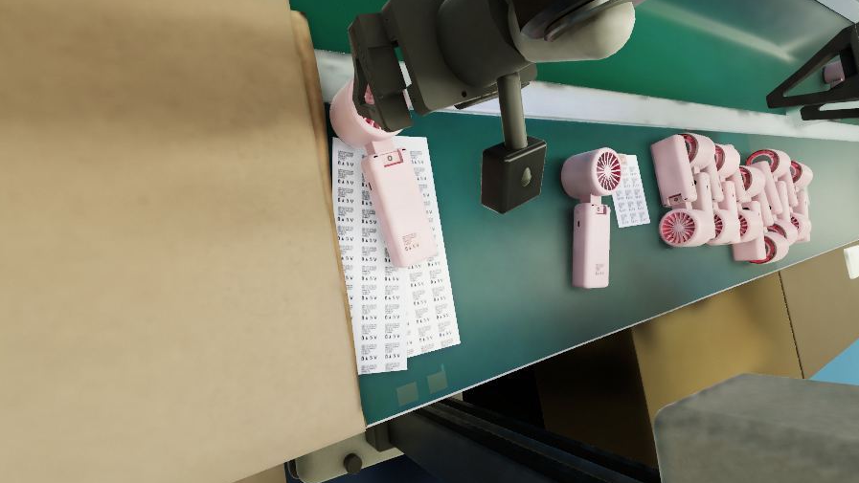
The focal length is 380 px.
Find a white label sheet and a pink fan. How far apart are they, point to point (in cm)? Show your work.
White label sheet: at (630, 190), depth ≈ 59.7 cm
Pink fan: at (386, 163), depth ≈ 35.1 cm
Offset across the image ≈ 36.3 cm
Depth offset = 59.7 - 35.1 = 24.6 cm
Total distance = √(offset across the image² + depth offset²) = √(36.3² + 24.6²) = 43.9 cm
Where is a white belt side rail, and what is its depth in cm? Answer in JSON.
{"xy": [603, 105], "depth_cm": 59.3}
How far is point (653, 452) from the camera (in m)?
0.787
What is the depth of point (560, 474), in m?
0.448
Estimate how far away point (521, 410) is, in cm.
113.0
